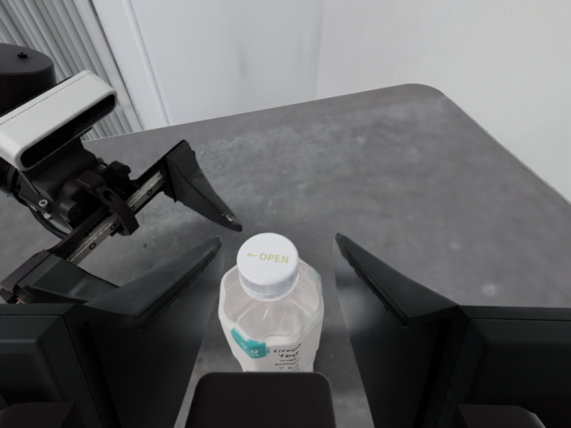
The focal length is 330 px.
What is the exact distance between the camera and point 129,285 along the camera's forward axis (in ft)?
0.26

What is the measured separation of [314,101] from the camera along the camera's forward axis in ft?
2.02

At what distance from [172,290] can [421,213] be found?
0.42 m

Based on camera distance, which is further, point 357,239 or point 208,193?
point 357,239

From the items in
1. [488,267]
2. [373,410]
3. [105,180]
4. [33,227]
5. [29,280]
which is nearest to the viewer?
[373,410]

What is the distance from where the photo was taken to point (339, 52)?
100.3 centimetres

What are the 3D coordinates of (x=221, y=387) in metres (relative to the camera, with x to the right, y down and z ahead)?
(-0.005, 0.015, 0.027)

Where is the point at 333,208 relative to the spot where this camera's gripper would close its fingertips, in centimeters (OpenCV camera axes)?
(7.0, -2.2, 32.6)

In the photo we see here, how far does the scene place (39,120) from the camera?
192mm

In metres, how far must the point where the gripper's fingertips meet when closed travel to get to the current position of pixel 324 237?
0.30

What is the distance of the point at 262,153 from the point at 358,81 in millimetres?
555

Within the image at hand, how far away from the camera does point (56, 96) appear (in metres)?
0.20

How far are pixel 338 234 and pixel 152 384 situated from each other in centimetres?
7.5

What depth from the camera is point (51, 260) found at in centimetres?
20.1

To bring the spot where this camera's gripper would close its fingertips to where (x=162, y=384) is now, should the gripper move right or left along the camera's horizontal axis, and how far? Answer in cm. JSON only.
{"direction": "left", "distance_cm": 2.4}

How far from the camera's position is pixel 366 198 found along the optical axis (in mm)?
461

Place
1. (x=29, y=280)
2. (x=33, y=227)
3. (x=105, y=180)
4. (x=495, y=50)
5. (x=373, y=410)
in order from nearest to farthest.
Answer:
(x=373, y=410), (x=29, y=280), (x=105, y=180), (x=33, y=227), (x=495, y=50)

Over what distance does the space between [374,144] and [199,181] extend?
1.165 ft

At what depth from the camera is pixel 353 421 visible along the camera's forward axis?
29.2 cm

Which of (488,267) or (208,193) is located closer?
(208,193)

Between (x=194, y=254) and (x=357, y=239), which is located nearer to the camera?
(x=194, y=254)

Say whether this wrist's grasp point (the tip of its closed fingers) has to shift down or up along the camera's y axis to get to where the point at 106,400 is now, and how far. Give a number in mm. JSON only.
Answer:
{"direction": "down", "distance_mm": 19}

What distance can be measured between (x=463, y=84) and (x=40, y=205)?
645 mm

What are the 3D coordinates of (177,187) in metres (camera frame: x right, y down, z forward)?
(-0.096, -0.023, 0.289)

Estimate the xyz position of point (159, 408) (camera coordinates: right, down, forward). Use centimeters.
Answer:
(-2.9, 4.5, 7.5)

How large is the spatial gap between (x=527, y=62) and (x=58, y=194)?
59.4 cm

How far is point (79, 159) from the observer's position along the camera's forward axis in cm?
24.2
